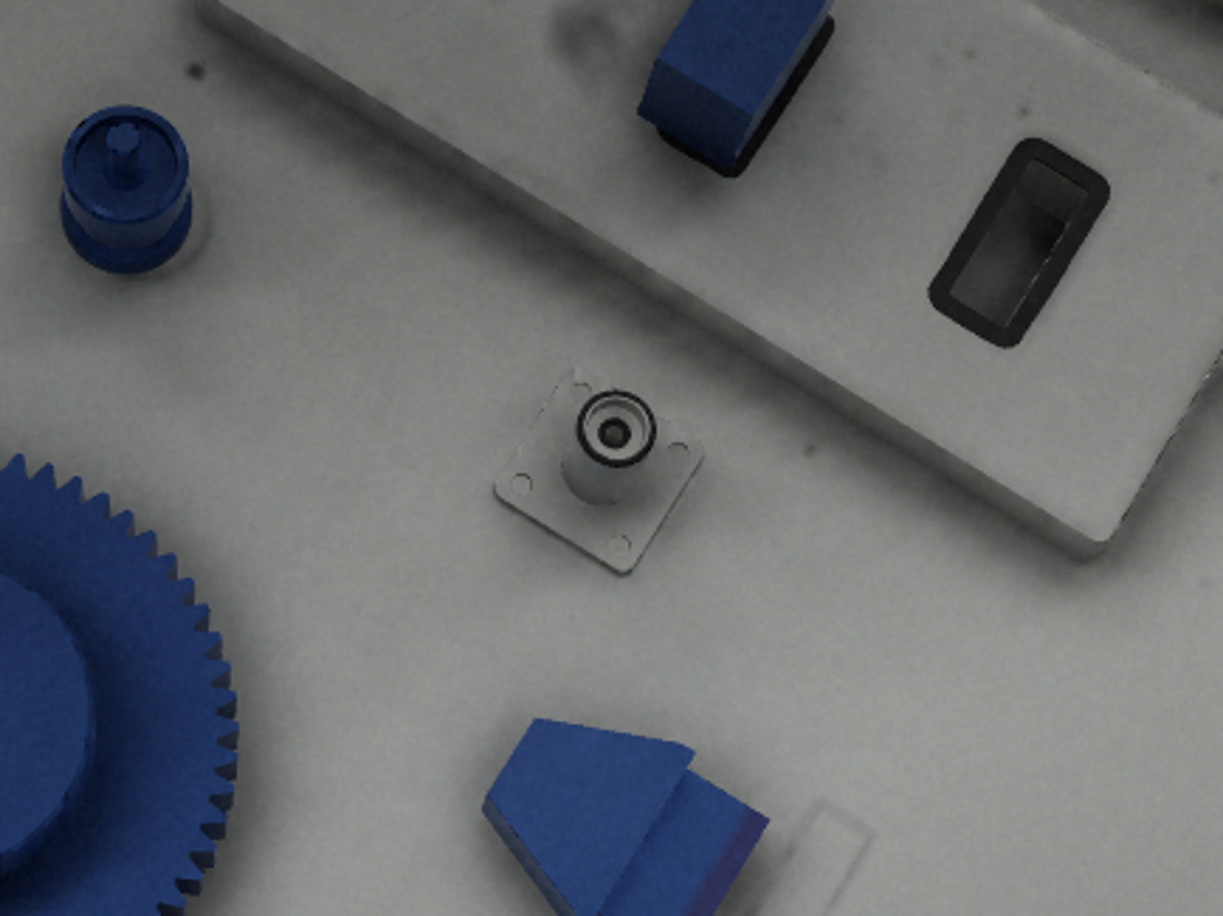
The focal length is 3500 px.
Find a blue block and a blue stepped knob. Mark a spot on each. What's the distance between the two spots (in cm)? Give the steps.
Blue block: at (660, 872), depth ~ 36.3 cm
Blue stepped knob: at (108, 190), depth ~ 37.1 cm
Offset across the image ~ 9.2 cm
Depth offset = 37.1 - 36.3 = 0.8 cm
Total distance = sqrt(offset across the image**2 + depth offset**2) = sqrt(9.2**2 + 0.8**2) = 9.2 cm
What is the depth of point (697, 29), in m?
0.369
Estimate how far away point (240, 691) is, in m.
0.372
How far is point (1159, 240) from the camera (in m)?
0.385
